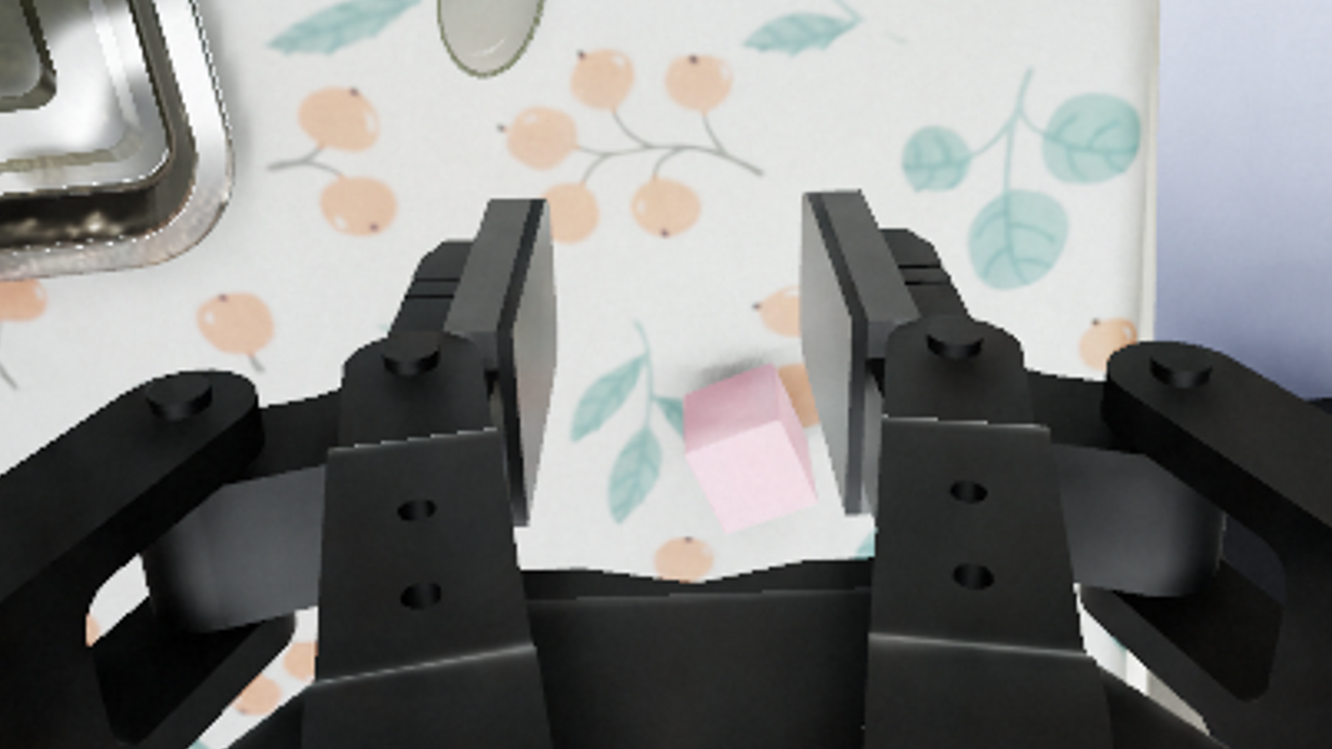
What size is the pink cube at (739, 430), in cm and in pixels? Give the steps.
True size: about 4.8 cm
Edges: (721, 381), (772, 516)
Apparent size = sqrt((772 - 721)^2 + (516 - 381)^2) = 144 px
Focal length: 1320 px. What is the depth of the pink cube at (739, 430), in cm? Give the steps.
Depth = focal length * true size / apparent size = 1320 * 4.8 / 144 = 44.0 cm
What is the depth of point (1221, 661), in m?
0.108
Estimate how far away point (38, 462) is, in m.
0.102
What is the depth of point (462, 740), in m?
0.065
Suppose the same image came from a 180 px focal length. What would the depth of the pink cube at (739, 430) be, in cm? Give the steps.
Depth = focal length * true size / apparent size = 180 * 4.8 / 144 = 6.0 cm
